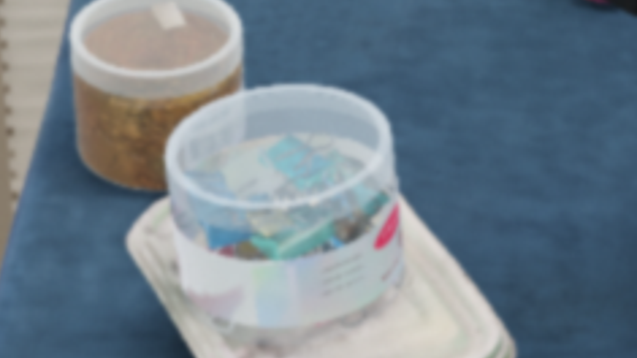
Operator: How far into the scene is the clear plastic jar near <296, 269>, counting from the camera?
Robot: 191 cm
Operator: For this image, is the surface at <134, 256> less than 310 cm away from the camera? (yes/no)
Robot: yes
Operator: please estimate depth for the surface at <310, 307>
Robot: 192 cm
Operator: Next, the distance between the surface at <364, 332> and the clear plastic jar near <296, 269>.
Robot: 5 cm
